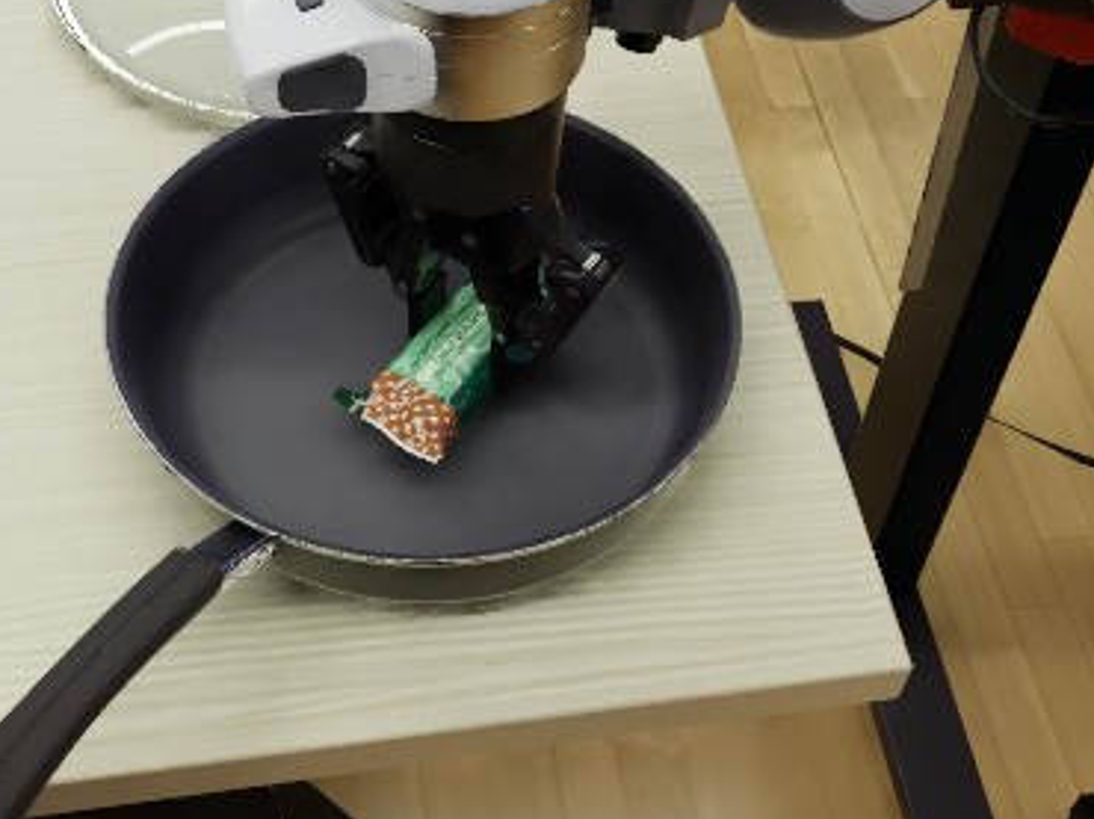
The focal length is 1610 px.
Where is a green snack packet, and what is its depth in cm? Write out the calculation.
Location: (427, 385)
Opposite edges: (406, 343), (469, 418)
Span in the image = √((469 − 406)² + (418 − 343)²) = 98 px
Physical span ≈ 4.5 cm
Depth = focal length × physical span ÷ span in the image = 1610 × 4.5 ÷ 98 = 73.9 cm
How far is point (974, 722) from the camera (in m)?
1.481
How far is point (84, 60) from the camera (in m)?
0.870
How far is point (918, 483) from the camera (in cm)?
129.0
